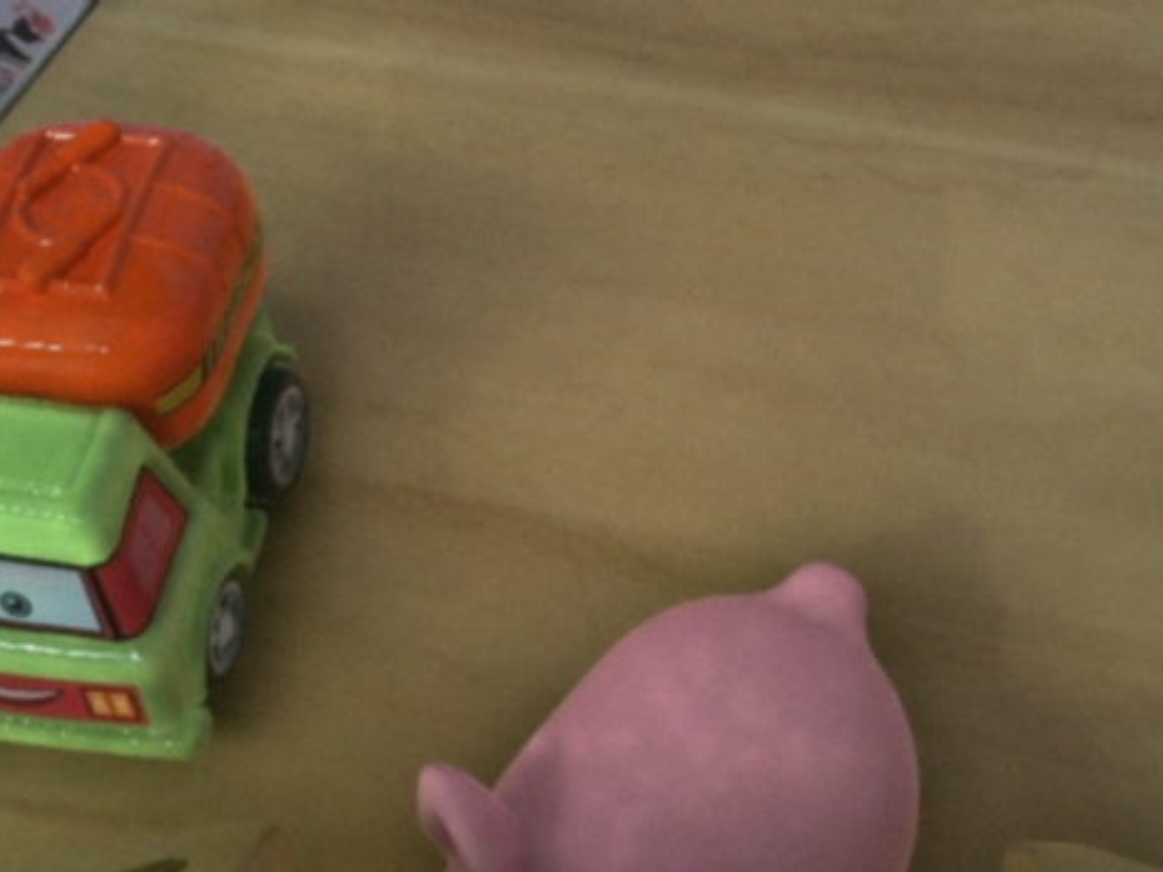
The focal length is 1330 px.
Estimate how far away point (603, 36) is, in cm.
18.5
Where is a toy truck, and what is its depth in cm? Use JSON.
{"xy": [6, 504], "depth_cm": 10.2}
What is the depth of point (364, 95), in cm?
17.8
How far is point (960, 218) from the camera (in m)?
0.163
